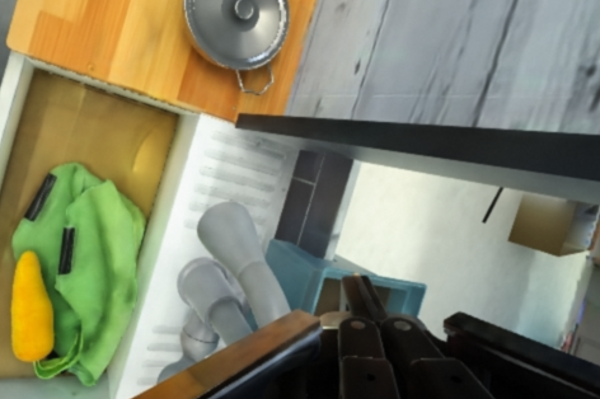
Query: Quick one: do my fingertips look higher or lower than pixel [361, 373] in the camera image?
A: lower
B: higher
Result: B
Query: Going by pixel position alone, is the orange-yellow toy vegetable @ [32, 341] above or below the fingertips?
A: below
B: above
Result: A
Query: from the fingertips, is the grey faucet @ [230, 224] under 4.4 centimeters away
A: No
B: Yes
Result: A
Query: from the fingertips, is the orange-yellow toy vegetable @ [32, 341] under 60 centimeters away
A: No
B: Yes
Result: B
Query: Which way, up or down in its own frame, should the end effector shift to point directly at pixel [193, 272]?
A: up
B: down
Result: B
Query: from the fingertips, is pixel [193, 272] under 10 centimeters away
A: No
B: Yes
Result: A
